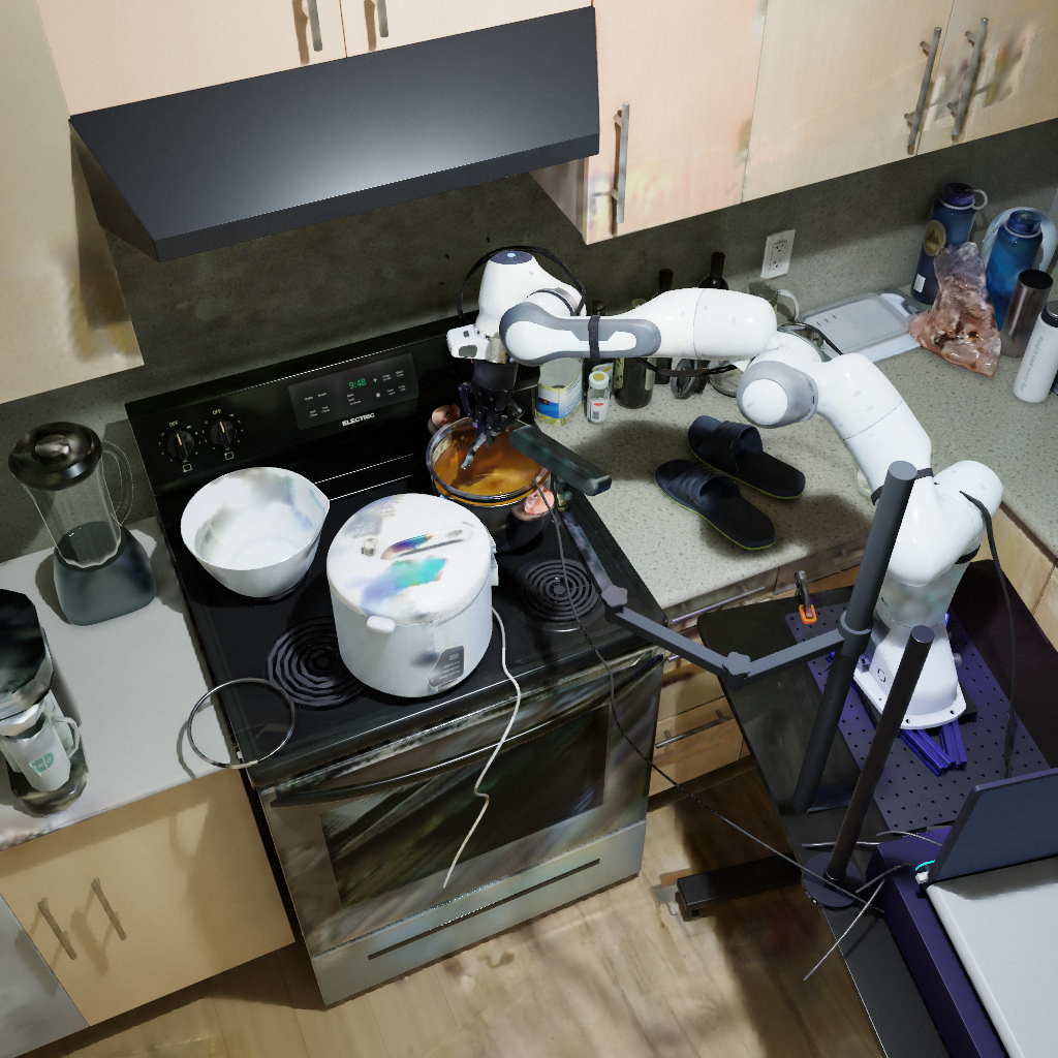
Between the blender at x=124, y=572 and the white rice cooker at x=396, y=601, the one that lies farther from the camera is the blender.
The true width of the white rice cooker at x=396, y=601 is 0.3 m.
